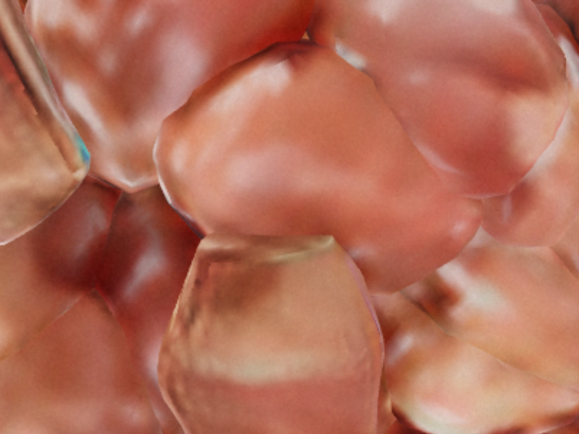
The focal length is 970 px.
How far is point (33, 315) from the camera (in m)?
0.11
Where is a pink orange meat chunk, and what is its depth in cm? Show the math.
Pixel: (290, 348)
Endpoints: (157, 374), (379, 379)
Size in pixels = √((379 − 157)² + (379 − 374)²) = 222 px
Real size ≈ 2.3 cm
Depth = focal length × real size ÷ size in pixels = 970 × 2.3 ÷ 222 = 10.0 cm
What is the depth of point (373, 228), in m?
0.10
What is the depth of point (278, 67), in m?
0.09
